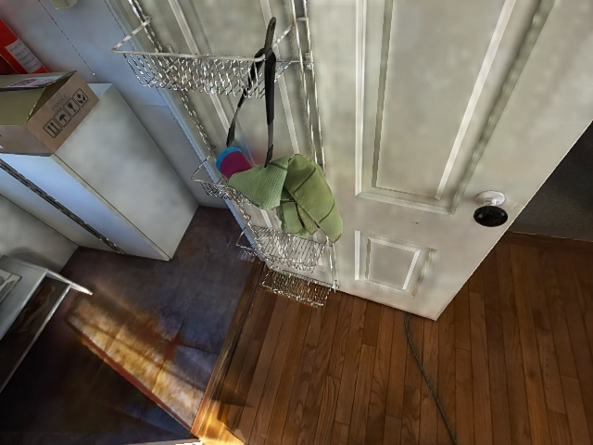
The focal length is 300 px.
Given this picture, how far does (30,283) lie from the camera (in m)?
1.321

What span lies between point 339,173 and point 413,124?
212 mm

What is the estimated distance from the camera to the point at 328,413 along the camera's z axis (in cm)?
112.2

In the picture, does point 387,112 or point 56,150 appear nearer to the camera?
point 387,112

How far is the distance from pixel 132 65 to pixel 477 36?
3.688 ft

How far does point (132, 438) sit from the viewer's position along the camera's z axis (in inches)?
46.31

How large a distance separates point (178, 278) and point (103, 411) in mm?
611

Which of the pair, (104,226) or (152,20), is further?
(104,226)

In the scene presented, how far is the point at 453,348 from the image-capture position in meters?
1.179

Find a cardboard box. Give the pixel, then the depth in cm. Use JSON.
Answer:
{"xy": [36, 127], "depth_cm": 91.5}

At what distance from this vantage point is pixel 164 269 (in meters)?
1.598

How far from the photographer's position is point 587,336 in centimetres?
113.0

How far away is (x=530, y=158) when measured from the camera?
493 millimetres

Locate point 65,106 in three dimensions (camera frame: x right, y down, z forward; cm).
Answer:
(-76.7, -38.6, 99.6)

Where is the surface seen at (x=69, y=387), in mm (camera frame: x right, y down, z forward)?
(-999, 730, 1324)

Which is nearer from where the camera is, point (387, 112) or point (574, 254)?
point (387, 112)

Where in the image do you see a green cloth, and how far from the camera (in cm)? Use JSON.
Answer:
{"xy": [300, 222], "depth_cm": 65.7}

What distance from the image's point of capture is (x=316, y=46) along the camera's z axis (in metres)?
0.474

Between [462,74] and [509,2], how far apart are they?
92 millimetres
